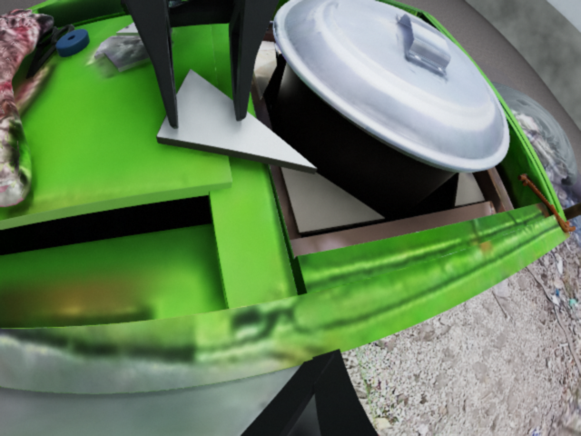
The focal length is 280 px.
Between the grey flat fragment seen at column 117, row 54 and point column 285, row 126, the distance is 7.1 inches.
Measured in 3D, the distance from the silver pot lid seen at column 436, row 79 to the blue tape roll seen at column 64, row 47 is 12.2 inches.
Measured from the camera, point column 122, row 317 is 5.7 inches away.
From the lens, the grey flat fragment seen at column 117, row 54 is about 6.3 inches away.
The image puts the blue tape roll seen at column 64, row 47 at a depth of 5.8 inches.
